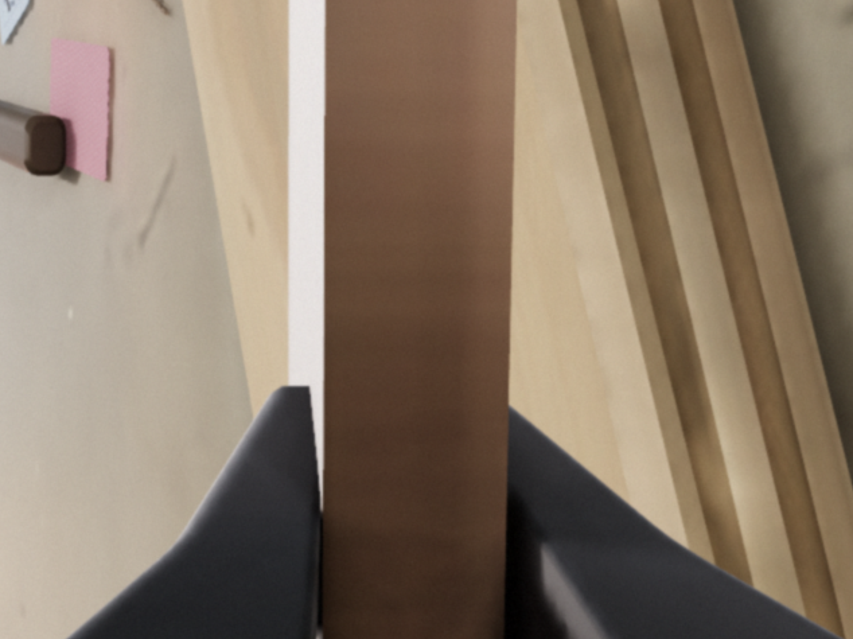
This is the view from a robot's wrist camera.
Advance the TCP 8 centimetres along its approach direction: would it remain short of the light wooden plank at column 711, row 71? Reply YES or NO. Answer: YES
In which lateral direction, left or right, does the light wooden plank at column 711, row 71 sit relative to the gripper? Answer: right
